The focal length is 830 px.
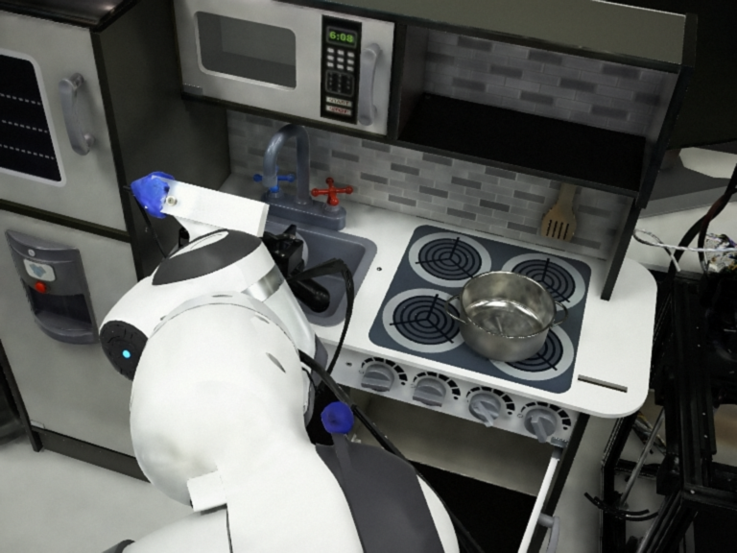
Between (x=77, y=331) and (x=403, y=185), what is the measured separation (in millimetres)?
523

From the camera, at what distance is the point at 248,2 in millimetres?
961

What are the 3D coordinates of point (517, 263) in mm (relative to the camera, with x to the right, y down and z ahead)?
(212, -18, 1175)

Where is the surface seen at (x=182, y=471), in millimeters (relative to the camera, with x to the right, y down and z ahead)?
(-101, 106, 449)

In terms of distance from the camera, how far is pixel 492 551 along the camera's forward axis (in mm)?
1326

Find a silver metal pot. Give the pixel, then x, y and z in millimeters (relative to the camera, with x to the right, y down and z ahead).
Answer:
(495,323), at (167, 61, 1084)

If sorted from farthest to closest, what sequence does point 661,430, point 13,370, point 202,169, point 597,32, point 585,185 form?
point 661,430 → point 13,370 → point 202,169 → point 585,185 → point 597,32

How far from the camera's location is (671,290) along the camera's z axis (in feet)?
4.030

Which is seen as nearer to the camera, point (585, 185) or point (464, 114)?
point (585, 185)

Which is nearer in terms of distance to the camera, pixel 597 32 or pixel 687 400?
pixel 597 32

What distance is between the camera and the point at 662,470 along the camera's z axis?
111.2cm

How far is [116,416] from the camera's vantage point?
53.38 inches

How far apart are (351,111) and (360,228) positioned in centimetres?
24.4

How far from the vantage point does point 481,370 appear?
3.358ft

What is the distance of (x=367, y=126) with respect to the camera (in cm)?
101.9

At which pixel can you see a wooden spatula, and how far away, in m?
(567, 215), 1.143 m

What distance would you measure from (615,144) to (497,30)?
244 millimetres

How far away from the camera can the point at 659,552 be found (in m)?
1.034

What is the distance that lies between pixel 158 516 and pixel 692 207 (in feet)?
3.429
